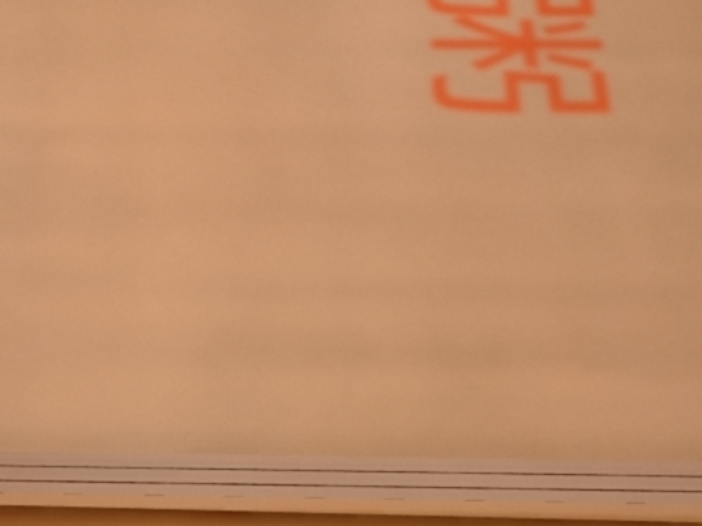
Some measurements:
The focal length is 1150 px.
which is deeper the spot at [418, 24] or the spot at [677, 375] the spot at [418, 24]
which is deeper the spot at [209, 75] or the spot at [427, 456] the spot at [209, 75]
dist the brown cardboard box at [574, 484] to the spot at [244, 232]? approximately 0.061 meters
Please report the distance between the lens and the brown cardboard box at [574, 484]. approximately 0.171 meters
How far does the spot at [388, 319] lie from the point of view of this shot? approximately 0.170 meters
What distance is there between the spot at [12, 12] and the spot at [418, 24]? approximately 0.071 meters
